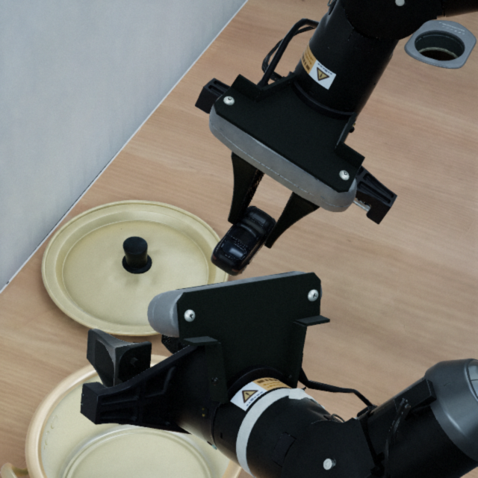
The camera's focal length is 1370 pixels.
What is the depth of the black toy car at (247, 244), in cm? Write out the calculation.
Real span ≈ 3.0 cm
Edge pixels: (228, 230), (258, 252)
Span in pixels = √((258 − 228)² + (252 − 230)²) = 37 px
Depth = focal length × real span / span in pixels = 1370 × 3.0 / 37 = 111.1 cm
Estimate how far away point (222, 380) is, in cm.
82.1
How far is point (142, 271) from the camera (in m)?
1.22
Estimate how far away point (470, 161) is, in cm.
136.1
